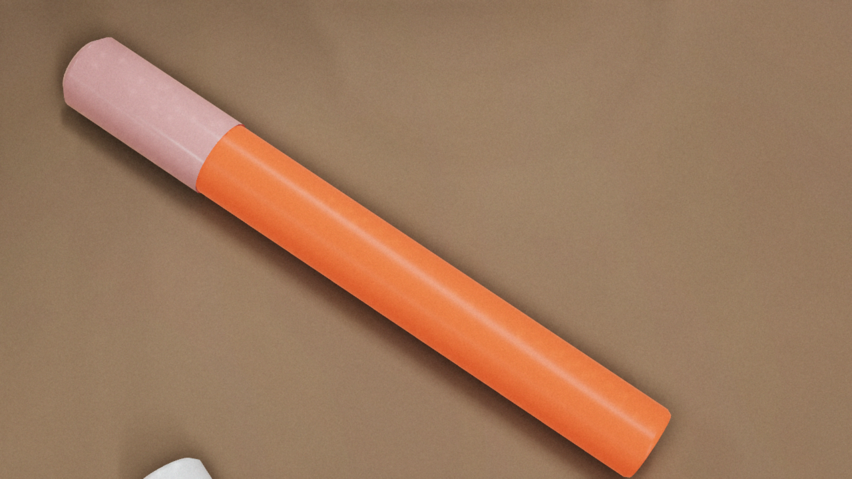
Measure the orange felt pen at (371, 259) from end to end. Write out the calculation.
True size: about 12.3 cm
Edges: (71, 59), (653, 447)
Apparent size = sqrt((653 - 71)^2 + (447 - 59)^2) = 699 px
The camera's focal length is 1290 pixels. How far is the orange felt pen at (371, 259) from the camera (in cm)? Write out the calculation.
Distance from the camera = focal length * true size / apparent size = 1290 * 12.3 / 699 = 22.7 cm
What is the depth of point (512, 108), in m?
0.258
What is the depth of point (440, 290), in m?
0.224
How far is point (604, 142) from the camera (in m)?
0.258
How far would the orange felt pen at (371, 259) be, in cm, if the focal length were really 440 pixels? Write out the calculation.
Distance from the camera = focal length * true size / apparent size = 440 * 12.3 / 699 = 7.7 cm
